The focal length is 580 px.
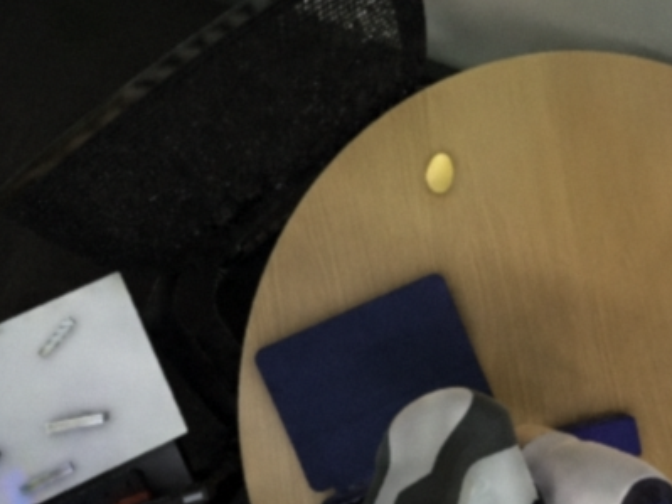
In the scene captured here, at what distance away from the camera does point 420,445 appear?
0.367 meters

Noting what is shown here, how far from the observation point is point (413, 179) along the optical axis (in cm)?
75.5

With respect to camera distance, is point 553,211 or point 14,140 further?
point 14,140

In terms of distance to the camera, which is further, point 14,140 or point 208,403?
point 14,140

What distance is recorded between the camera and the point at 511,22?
1.102 meters

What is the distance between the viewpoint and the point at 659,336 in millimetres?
719

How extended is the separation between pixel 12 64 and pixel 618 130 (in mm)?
1469

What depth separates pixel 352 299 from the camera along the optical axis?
0.749 m

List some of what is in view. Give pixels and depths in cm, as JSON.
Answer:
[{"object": "black mesh chair", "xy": [233, 309], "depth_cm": 102.1}]

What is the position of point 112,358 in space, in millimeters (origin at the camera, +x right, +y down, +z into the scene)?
(-250, 121, 725)

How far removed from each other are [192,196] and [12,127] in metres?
1.077

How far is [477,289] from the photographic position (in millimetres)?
739

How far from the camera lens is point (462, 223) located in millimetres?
747

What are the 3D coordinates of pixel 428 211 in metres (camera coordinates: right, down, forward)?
(0.126, -0.054, 0.751)

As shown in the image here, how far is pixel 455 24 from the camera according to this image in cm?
119.5

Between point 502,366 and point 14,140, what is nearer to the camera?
point 502,366

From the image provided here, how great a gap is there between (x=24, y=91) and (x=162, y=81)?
117.5cm

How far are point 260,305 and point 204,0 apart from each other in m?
1.107
